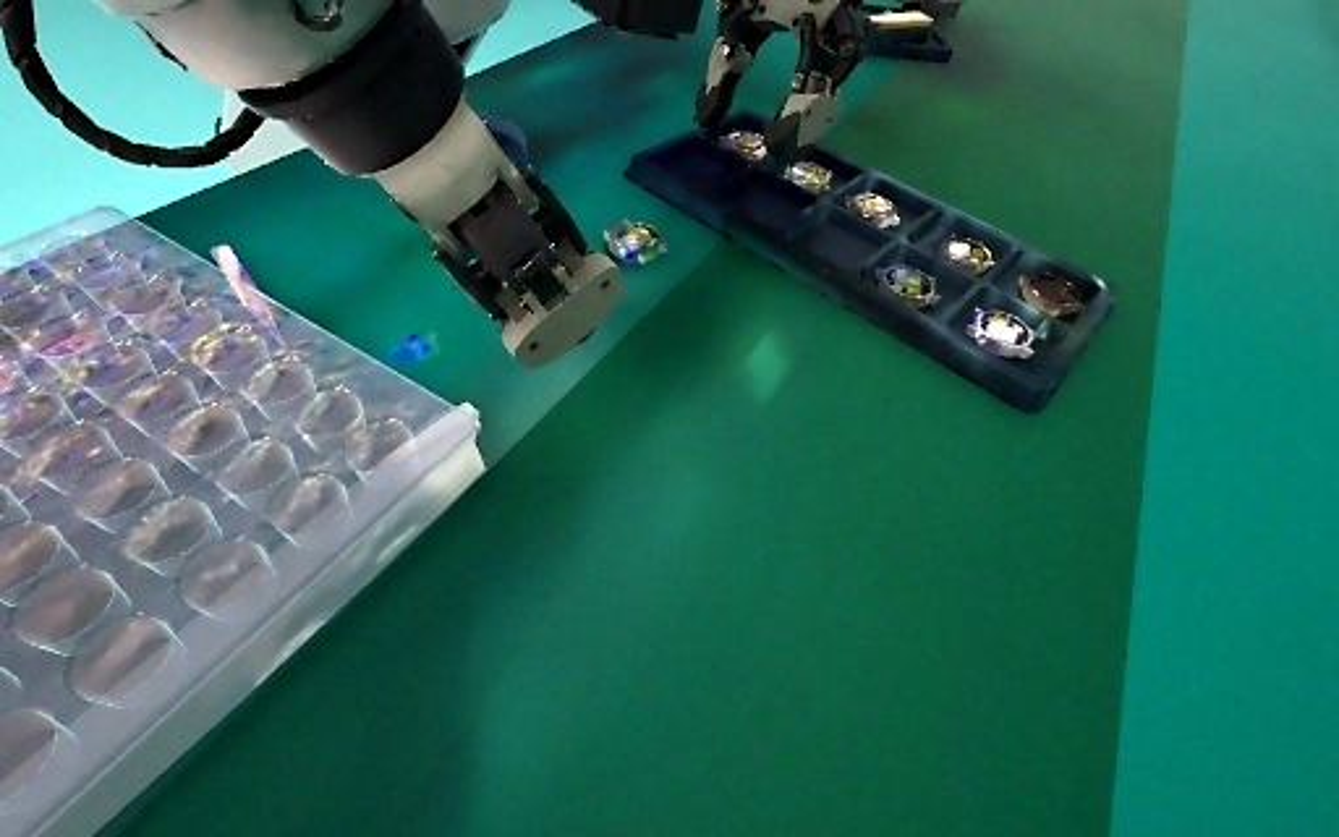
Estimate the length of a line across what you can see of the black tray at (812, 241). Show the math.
Physical size ≈ 35.3 cm
Edge pixels: (659, 143), (1082, 355)
Apparent size = √((1082 − 659)² + (355 − 143)²) = 473 px
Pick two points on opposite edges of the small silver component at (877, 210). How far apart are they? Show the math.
Physical size ≈ 4.5 cm
Edge pixels: (848, 196), (899, 221)
Apparent size = √((899 − 848)² + (221 − 196)²) = 57 px
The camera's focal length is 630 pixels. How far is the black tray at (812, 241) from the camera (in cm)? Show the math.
Distance from the camera = focal length × physical size ÷ apparent size = 630 × 35.3 ÷ 473 = 47.0 cm
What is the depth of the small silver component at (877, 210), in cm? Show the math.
Distance from the camera = focal length × physical size ÷ apparent size = 630 × 4.5 ÷ 57 = 49.7 cm
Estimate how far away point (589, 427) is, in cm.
34.2
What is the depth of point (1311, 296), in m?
0.496
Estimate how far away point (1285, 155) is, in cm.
67.1
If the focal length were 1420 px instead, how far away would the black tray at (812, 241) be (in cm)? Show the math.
Distance from the camera = focal length × physical size ÷ apparent size = 1420 × 35.3 ÷ 473 = 106.0 cm
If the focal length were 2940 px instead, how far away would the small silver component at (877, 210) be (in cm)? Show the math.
Distance from the camera = focal length × physical size ÷ apparent size = 2940 × 4.5 ÷ 57 = 232.1 cm
